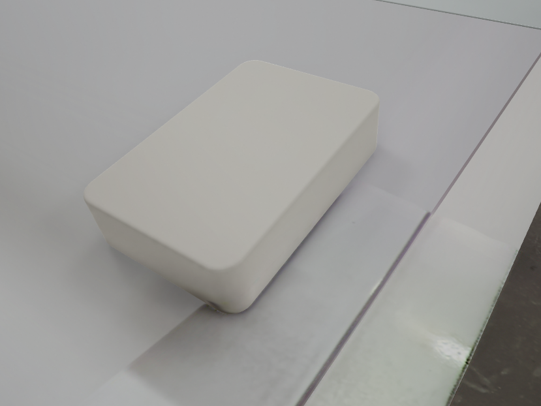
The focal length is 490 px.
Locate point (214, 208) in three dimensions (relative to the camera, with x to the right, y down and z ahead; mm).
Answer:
(-37, 4, 320)

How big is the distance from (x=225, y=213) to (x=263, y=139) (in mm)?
78

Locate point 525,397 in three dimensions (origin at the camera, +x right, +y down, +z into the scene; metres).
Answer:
(0.139, 0.106, 0.266)

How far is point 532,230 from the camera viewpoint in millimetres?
344

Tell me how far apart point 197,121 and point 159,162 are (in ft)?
0.174

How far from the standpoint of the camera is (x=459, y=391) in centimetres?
27.2

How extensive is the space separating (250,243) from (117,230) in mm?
104

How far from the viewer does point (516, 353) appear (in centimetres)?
28.4

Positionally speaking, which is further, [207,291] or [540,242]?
[540,242]

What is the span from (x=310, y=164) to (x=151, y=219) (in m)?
0.115

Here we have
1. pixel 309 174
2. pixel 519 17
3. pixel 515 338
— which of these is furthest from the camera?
pixel 519 17

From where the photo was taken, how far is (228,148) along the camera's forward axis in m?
0.363

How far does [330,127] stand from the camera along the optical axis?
368 millimetres

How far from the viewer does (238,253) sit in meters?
0.292

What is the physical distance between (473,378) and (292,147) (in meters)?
0.190

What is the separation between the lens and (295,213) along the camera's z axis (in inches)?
12.96

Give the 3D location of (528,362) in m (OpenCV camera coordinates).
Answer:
(0.147, 0.091, 0.279)

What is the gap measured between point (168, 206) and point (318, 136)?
0.122 metres

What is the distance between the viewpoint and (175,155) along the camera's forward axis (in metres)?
0.363

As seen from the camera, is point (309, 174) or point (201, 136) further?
point (201, 136)

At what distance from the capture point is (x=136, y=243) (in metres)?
0.331

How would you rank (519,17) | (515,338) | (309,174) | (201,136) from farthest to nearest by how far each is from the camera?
(519,17) → (201,136) → (309,174) → (515,338)

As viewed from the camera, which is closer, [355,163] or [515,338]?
[515,338]
